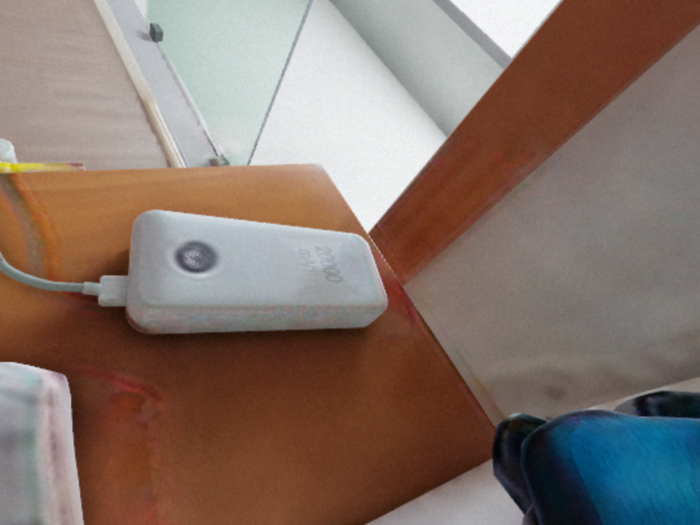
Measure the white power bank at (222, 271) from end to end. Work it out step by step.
True size ≈ 15.2 cm
Edges: (128, 271), (377, 271)
Size in pixels = 377 - 128 = 249 px
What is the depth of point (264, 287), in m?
0.21
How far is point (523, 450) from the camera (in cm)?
7.6
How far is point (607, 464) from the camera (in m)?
0.07
